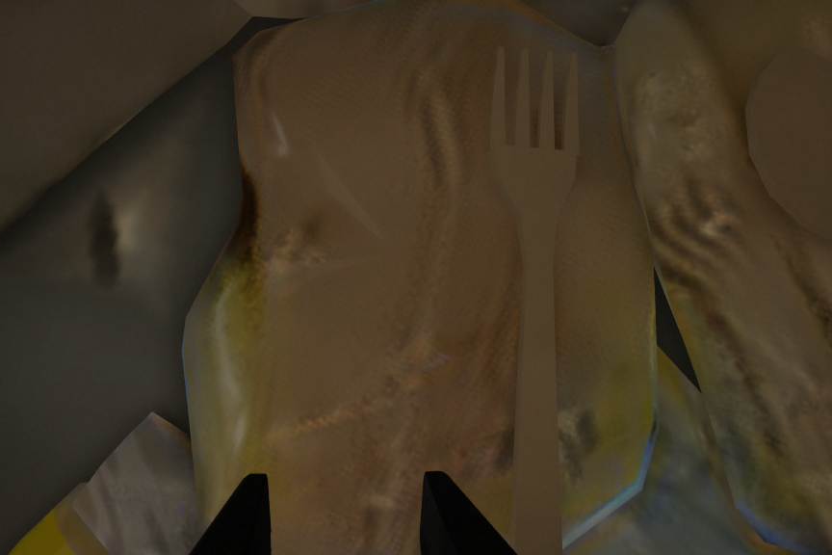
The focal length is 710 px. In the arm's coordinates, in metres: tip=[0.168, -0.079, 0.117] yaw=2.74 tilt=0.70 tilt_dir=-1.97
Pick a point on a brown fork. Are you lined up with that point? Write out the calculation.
Brown fork: pixel (525, 182)
Going straight down, the gripper lands at: (341, 482)
Gap right in the image ~ 0.046 m
Gap up in the image ~ 0.068 m
Image right, in the arm's axes = (cos(yaw), sin(yaw)) = (cos(2.74), sin(2.74)) = (-0.920, 0.391)
Image up, in the arm's axes = (-sin(yaw), cos(yaw)) = (-0.391, -0.920)
Move = gap right * image right + gap up * image up = 0.046 * (-0.920, 0.391) + 0.068 * (-0.391, -0.920) = (-0.069, -0.045) m
New position = tip + move = (0.168, -0.079) + (-0.069, -0.045) = (0.099, -0.124) m
Distance to move = sqrt((-0.069)**2 + (-0.045)**2) = 0.082 m
Lined up (within 0.02 m)? 0.082 >= 0.02, so no
